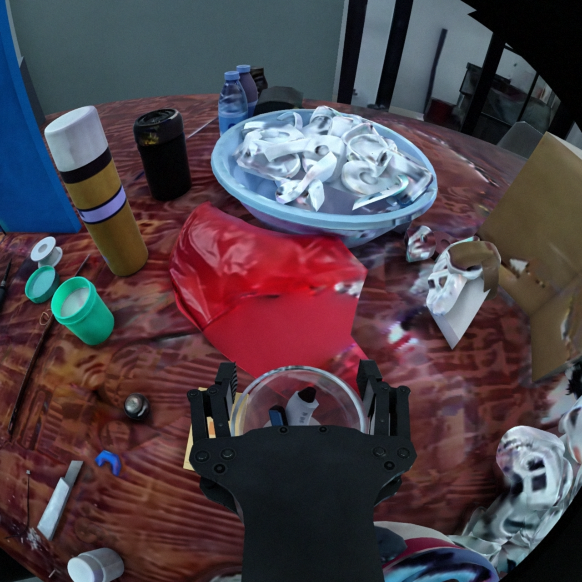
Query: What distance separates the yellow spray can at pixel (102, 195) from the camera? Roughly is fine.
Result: 28 cm.
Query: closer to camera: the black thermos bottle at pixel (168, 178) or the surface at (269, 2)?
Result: The black thermos bottle at pixel (168, 178).
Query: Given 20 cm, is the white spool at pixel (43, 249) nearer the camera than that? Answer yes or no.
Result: No.
